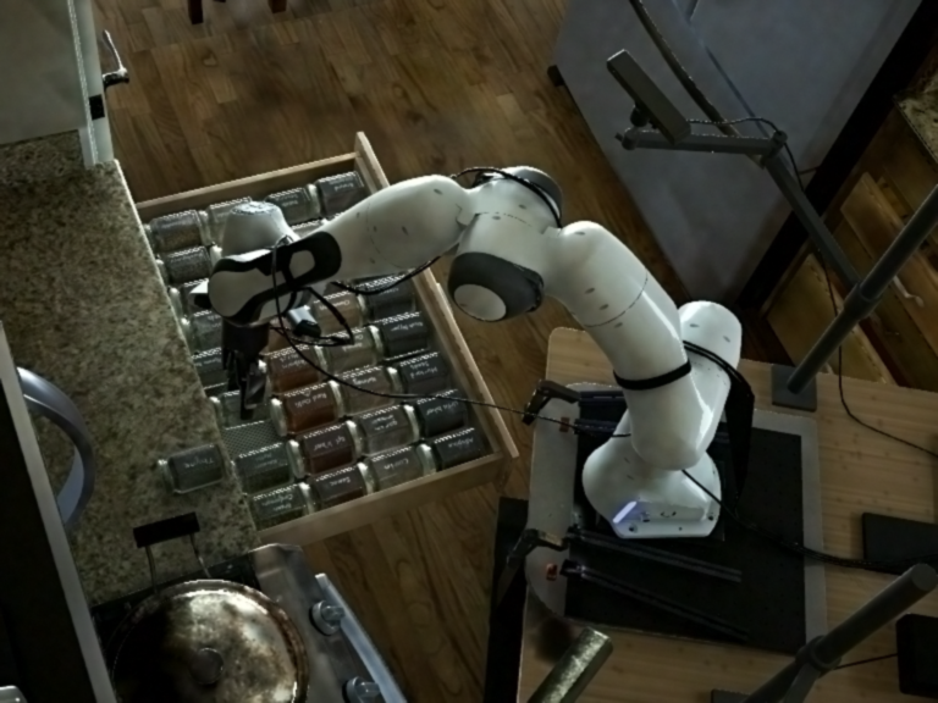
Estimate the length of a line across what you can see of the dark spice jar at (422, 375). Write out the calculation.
Physical span ≈ 8.7 cm
Edges: (399, 382), (448, 368)
Span in pixels = √((448 - 399)² + (382 - 368)²) = 51 px
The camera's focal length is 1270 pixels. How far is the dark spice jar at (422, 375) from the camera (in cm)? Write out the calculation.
Depth = focal length × physical span / span in pixels = 1270 × 8.7 / 51 = 216.6 cm
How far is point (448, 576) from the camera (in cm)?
285.8
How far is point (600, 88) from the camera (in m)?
3.365
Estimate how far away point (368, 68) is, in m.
3.573
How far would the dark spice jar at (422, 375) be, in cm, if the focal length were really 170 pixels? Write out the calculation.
Depth = focal length × physical span / span in pixels = 170 × 8.7 / 51 = 29.0 cm
